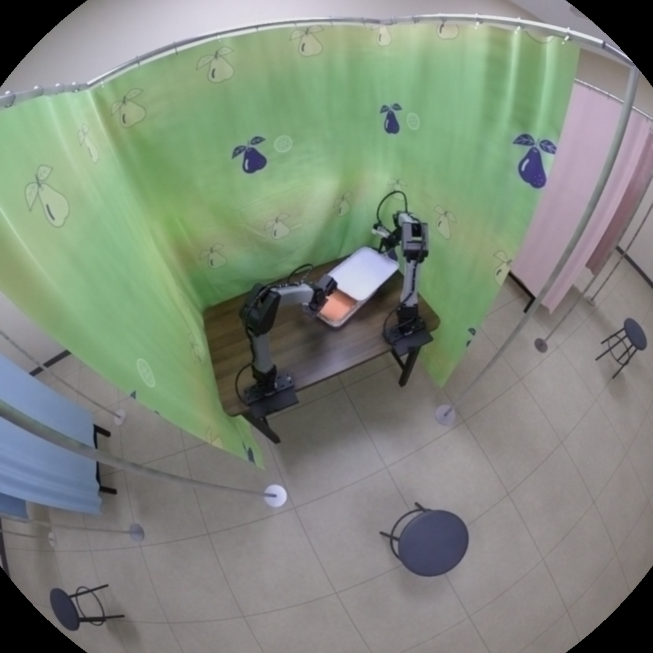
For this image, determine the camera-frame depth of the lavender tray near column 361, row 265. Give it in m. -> 1.28
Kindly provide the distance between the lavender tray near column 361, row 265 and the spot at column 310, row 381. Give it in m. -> 0.58
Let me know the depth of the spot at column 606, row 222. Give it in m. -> 0.99
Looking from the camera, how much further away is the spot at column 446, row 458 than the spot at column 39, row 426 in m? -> 1.26
